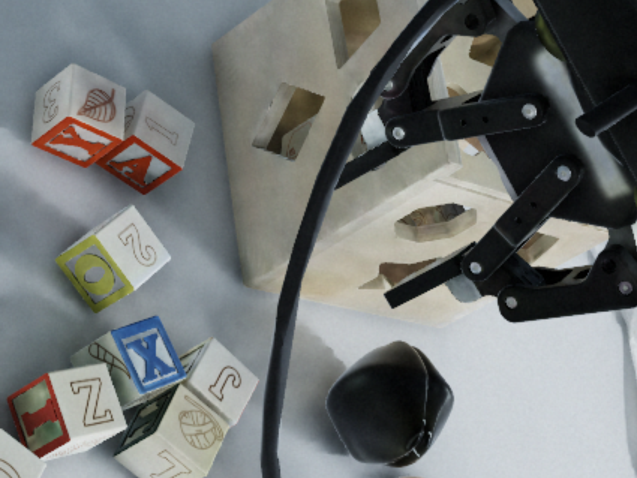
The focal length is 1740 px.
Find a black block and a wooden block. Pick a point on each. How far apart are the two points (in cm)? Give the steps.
Black block: pixel (406, 417), depth ≈ 82.3 cm
Wooden block: pixel (84, 107), depth ≈ 77.7 cm
Offset across the image ≈ 20.3 cm
Depth offset = 82.3 - 77.7 = 4.6 cm
Straight-line distance = √(offset across the image² + depth offset²) = √(20.3² + 4.6²) = 20.8 cm
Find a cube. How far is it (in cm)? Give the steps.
Pixel: (90, 412)
Edge pixels: (16, 428), (116, 394)
Span in the image = √((116 - 16)² + (428 - 394)²) = 106 px
Physical span ≈ 4.2 cm
Depth = focal length · physical span / span in the image = 1740 · 4.2 / 106 = 68.9 cm
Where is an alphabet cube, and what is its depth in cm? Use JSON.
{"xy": [162, 430], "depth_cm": 72.9}
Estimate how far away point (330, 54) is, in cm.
83.8
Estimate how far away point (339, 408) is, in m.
0.83
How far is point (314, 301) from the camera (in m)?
0.88
